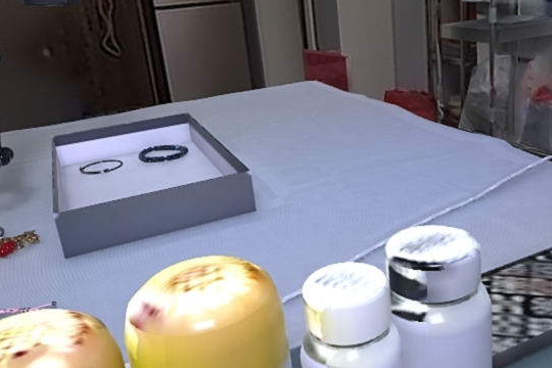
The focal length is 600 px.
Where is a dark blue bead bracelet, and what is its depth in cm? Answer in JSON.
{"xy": [144, 159], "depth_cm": 76.7}
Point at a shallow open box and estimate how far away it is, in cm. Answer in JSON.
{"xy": [169, 203], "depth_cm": 55.3}
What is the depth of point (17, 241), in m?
0.553
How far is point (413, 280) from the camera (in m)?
0.277
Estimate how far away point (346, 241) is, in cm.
51.7
